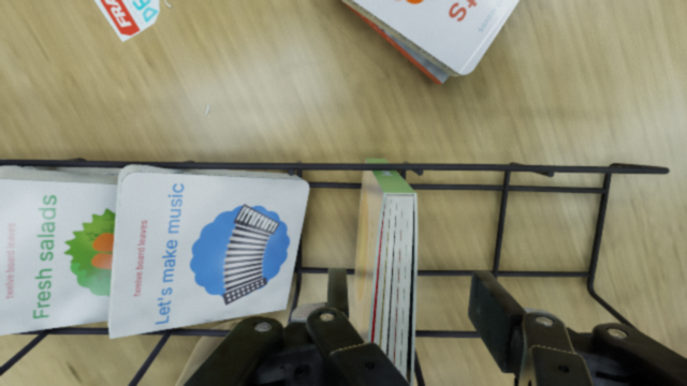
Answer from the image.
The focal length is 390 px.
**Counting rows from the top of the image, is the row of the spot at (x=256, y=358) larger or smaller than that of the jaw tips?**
Larger

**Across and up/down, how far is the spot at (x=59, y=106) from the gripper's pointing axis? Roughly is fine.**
Left 0.20 m, up 0.08 m

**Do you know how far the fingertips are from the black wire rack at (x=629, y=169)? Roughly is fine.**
0.14 m

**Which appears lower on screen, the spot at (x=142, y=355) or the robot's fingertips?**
The spot at (x=142, y=355)

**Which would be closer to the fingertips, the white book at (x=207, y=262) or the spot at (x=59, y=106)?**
The white book at (x=207, y=262)

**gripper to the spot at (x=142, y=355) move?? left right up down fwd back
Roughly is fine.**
Left 0.17 m, down 0.10 m, forward 0.09 m

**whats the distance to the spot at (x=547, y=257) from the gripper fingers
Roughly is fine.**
0.15 m

